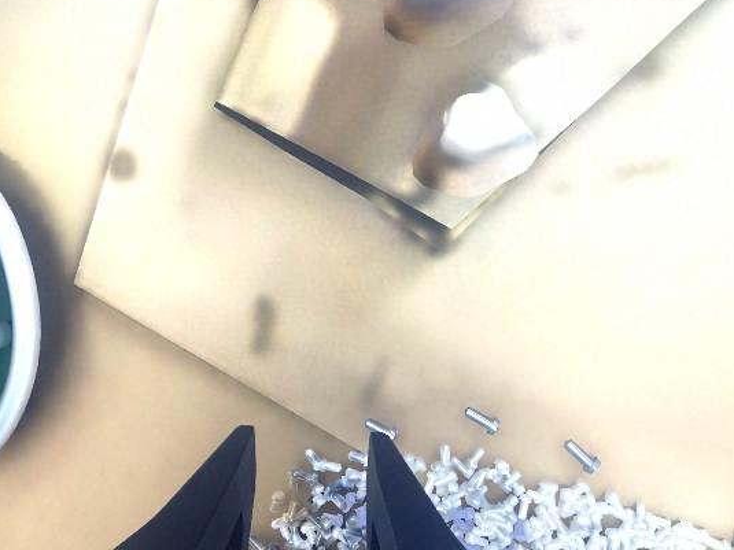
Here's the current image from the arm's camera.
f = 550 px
From fingertips to point [493, 170], what's the distance? Tell me briefly. Answer: 10.0 centimeters from the fingertips.
Report point [598, 96]'s offset above or below the gripper's aim line in the end effector's frame. Answer in a sentence. Answer: It's 5.3 centimeters up.
To center the gripper on point [598, 96], go left or right? Answer in a sentence. Answer: The answer is right.
How much space is there between your fingertips and point [30, 298]? Answer in a sentence. Answer: I'd put it at 12.1 centimeters.
Moving forward 5.7 centimeters along where it's aimed, does the hand stay short of point [598, 96]? Write 1 for yes and 0 for no. Answer: 1
